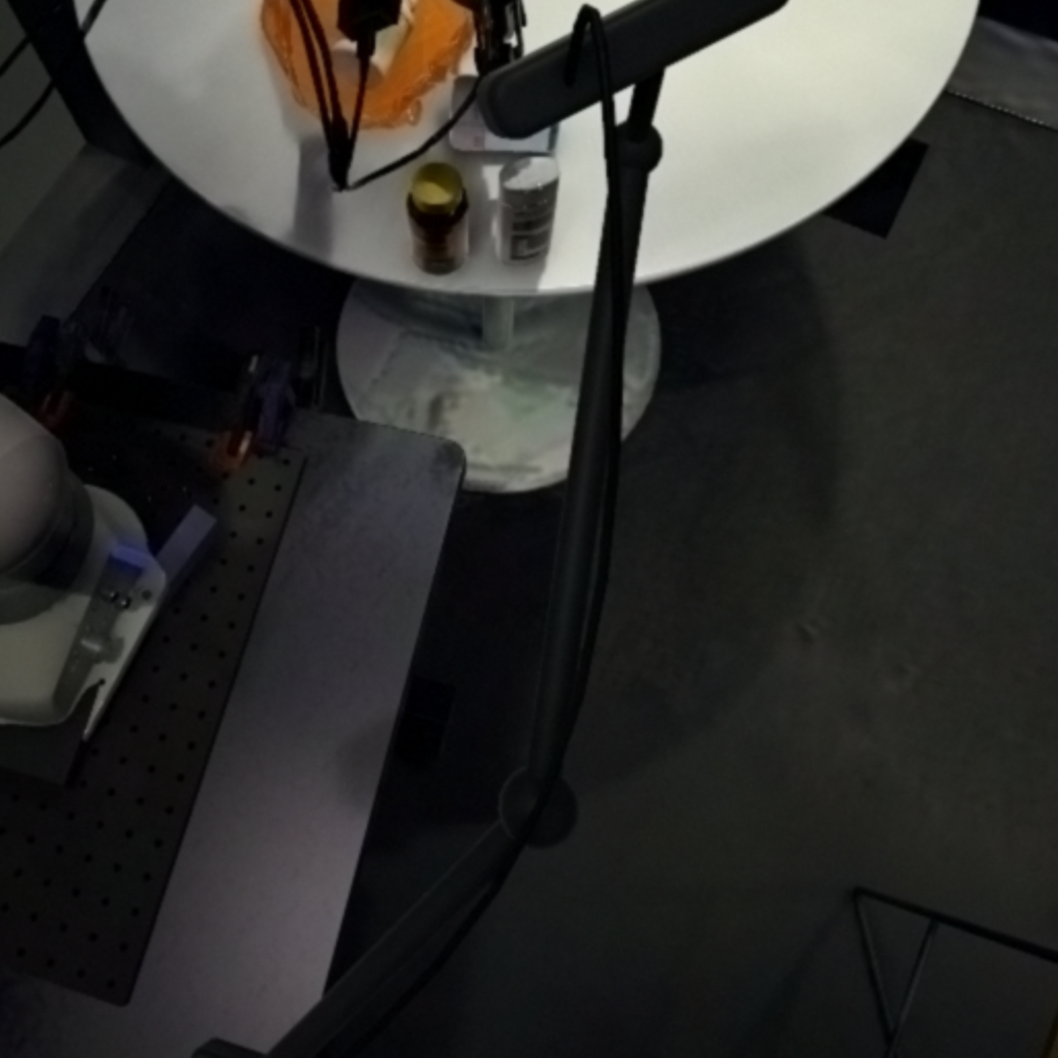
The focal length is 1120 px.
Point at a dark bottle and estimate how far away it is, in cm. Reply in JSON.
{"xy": [440, 248], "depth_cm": 91.3}
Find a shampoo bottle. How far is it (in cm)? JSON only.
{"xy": [520, 248], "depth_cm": 92.9}
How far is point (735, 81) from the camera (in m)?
1.020
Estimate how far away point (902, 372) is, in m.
2.007
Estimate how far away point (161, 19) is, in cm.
109.2
